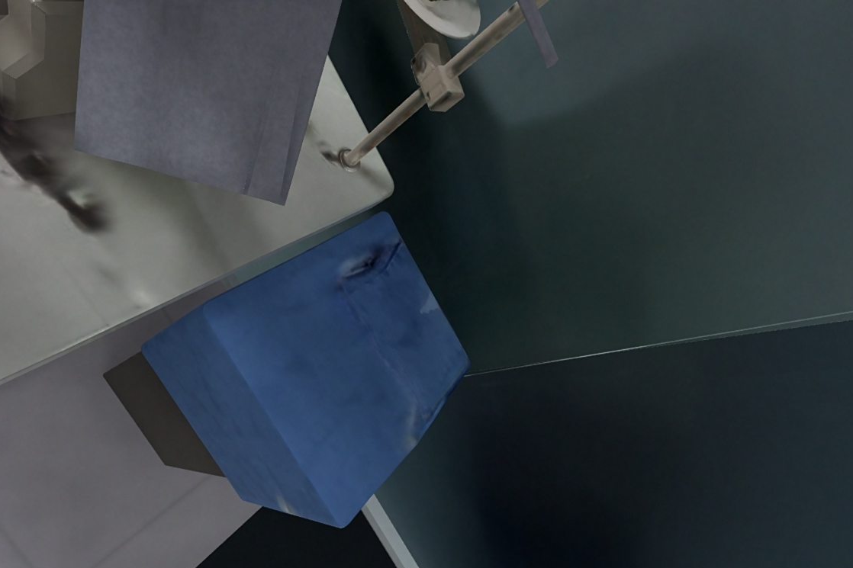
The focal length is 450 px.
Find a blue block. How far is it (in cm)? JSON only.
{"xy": [259, 386], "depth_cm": 47.6}
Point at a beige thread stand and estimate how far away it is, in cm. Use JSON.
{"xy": [428, 27], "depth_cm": 44.0}
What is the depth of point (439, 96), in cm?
43.6
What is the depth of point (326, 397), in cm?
52.5
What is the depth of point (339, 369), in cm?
54.3
